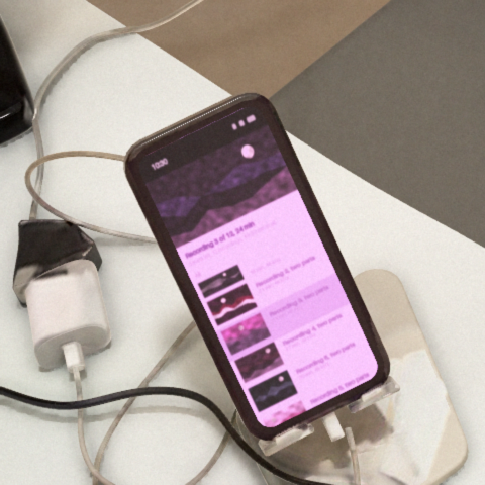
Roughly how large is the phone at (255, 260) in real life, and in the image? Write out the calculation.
True size ≈ 18.3 cm
Edge pixels: (187, 116), (340, 438)
Size in pixels = √((340 − 187)² + (438 − 116)²) = 357 px
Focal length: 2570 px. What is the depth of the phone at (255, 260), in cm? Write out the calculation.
Depth = focal length × true size ÷ size in pixels = 2570 × 18.3 ÷ 357 = 131.7 cm
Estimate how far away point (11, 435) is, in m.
1.390
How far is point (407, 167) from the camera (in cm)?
185.5
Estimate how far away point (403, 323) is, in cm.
137.5
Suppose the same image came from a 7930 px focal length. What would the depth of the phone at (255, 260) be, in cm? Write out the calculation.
Depth = focal length × true size ÷ size in pixels = 7930 × 18.3 ÷ 357 = 406.5 cm
